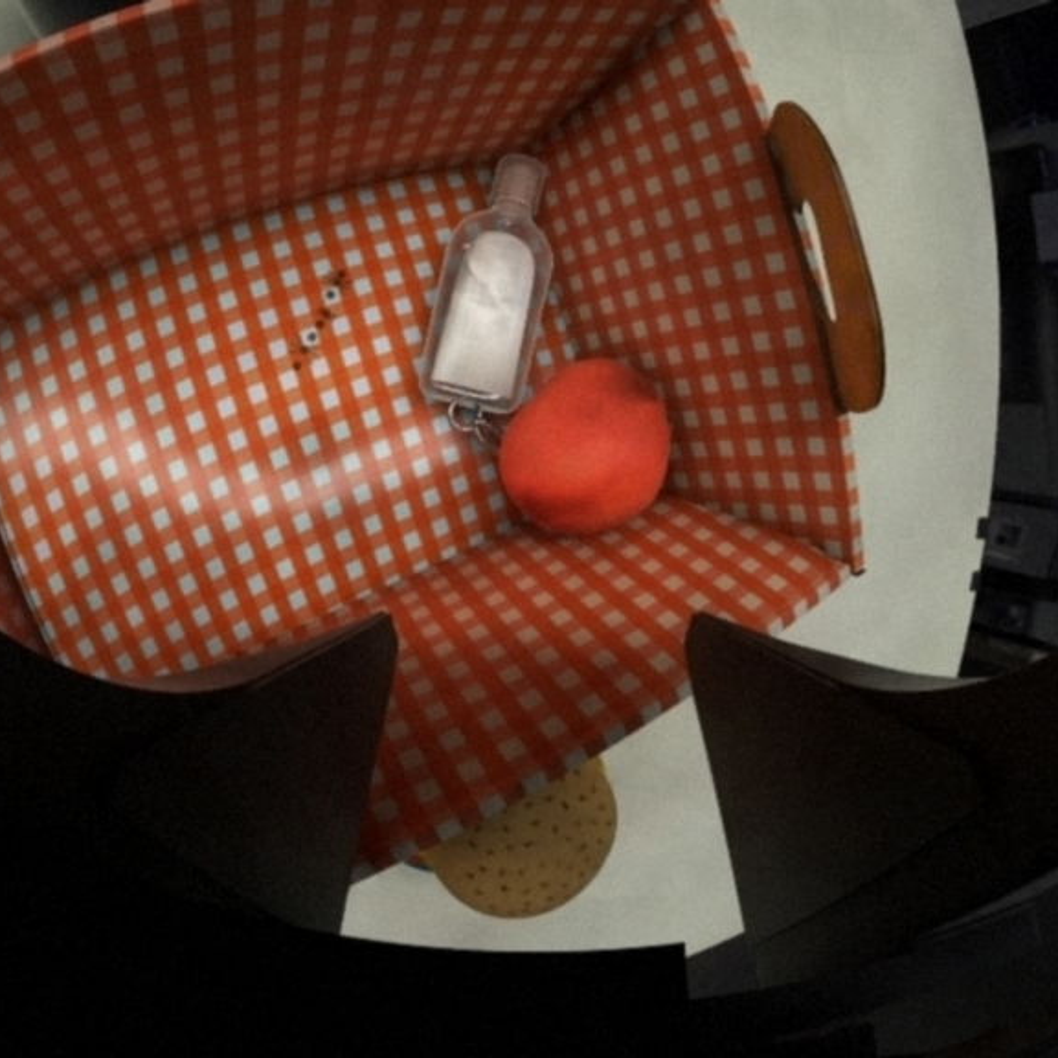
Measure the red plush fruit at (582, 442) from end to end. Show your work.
Real span ≈ 4.8 cm
Edge pixels: (534, 394), (646, 506)
Apparent span = √((646 − 534)² + (506 − 394)²) = 158 px
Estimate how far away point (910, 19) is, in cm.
30.7
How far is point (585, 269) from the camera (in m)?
0.193
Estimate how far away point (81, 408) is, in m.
0.145
